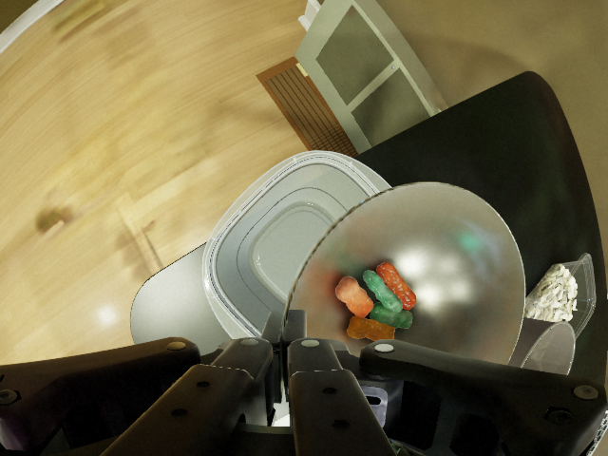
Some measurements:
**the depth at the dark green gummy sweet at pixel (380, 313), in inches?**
Around 6.2 in

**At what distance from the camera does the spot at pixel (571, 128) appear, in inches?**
Around 15.2 in

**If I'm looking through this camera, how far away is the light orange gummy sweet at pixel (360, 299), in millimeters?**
Around 152 mm

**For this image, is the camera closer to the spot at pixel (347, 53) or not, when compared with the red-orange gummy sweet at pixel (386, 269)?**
No

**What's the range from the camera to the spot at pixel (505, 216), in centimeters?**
Around 34.8 cm

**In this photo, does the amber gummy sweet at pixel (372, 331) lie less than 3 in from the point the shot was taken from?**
No

